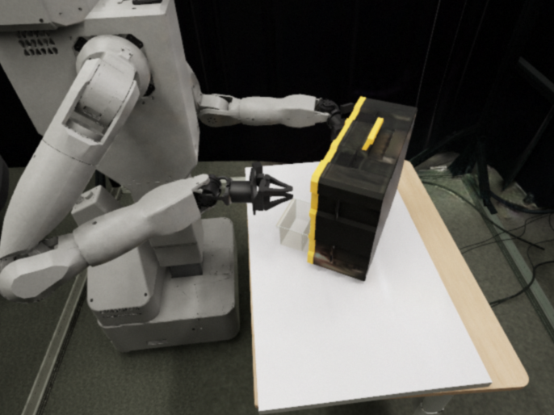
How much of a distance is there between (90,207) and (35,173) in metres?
0.504

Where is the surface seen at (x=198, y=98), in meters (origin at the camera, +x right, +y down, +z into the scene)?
(-0.287, -0.399, 1.388)

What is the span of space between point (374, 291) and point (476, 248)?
1.175m

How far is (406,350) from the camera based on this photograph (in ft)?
2.801

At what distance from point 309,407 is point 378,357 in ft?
0.606

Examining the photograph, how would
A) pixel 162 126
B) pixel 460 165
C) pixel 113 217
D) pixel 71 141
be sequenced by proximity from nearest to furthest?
pixel 71 141 → pixel 113 217 → pixel 162 126 → pixel 460 165

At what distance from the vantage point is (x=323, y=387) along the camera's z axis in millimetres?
804

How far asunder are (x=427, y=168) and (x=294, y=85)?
969mm

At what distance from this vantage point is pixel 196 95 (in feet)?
4.499

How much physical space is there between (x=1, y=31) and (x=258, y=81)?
1.449 metres

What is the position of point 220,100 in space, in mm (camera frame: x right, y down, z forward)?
(-210, -400, 1422)

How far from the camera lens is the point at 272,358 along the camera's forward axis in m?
0.852

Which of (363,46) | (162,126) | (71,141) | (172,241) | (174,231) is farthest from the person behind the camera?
(363,46)

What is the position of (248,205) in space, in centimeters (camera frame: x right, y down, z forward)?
(-9.1, -0.7, 120.5)

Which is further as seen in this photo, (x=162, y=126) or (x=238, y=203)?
(x=238, y=203)

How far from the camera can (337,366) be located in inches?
32.85

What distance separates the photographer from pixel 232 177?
91.54 inches

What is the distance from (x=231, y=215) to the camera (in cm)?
208.8

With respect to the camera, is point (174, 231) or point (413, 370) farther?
point (174, 231)

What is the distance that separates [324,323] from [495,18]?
6.082 ft

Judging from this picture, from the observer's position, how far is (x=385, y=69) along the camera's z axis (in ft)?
6.503

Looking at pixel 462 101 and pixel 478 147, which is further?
pixel 462 101

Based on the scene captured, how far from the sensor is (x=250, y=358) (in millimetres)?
1519
